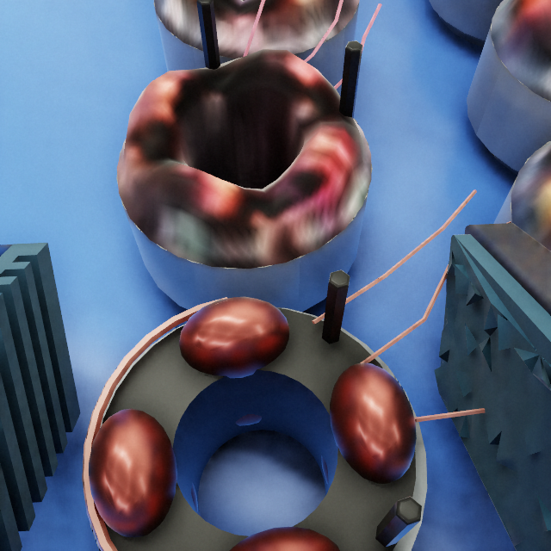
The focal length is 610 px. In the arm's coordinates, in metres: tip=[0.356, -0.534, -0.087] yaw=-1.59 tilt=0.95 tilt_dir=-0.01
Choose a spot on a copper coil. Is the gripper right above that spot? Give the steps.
Copper coil: pixel (273, 159)
Spot straight below the gripper: (254, 363)
Gap right in the picture ~ 0.004 m
Gap up in the picture ~ 0.030 m
Picture right, in the arm's axes = (cos(yaw), sin(yaw)) = (cos(-1.59), sin(-1.59)) = (-0.019, -1.000)
Picture up, in the arm's axes = (-sin(yaw), cos(yaw)) = (1.000, -0.019)
Move = gap right * picture right + gap up * picture up = 0.004 * (-0.019, -1.000) + 0.030 * (1.000, -0.019) = (0.030, -0.005) m
Target = tip + move = (0.356, -0.534) + (0.030, -0.005) = (0.386, -0.539) m
Distance to move = sqrt(0.030**2 + (-0.005)**2) = 0.030 m
Lined up (within 0.02 m)? 0.030 >= 0.02, so no
